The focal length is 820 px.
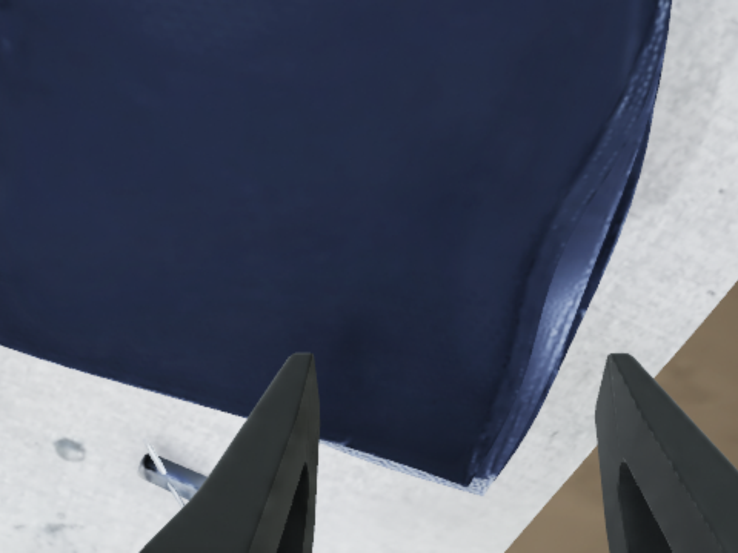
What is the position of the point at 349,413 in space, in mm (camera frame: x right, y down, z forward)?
(-4, 26, 158)

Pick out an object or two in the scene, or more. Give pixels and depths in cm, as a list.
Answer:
- small dark bar [188, 480]: 26.3 cm

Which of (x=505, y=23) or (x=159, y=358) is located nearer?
(x=505, y=23)

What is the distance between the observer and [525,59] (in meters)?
0.118

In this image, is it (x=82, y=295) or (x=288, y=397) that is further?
(x=82, y=295)

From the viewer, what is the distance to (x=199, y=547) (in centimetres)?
7.7

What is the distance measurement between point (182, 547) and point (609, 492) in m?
0.062

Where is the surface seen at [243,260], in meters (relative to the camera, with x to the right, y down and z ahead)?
(-0.021, -0.003, 0.142)

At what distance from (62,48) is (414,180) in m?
0.056

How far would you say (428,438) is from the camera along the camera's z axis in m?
0.159

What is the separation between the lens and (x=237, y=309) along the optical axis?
14.7cm

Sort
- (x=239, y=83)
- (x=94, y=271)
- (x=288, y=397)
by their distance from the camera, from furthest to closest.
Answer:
(x=94, y=271) → (x=239, y=83) → (x=288, y=397)

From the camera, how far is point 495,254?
0.136 metres

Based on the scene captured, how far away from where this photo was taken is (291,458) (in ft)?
0.318

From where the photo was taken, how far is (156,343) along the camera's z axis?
15.3cm

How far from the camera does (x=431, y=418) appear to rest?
0.513 ft

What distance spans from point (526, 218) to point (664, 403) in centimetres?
4.2
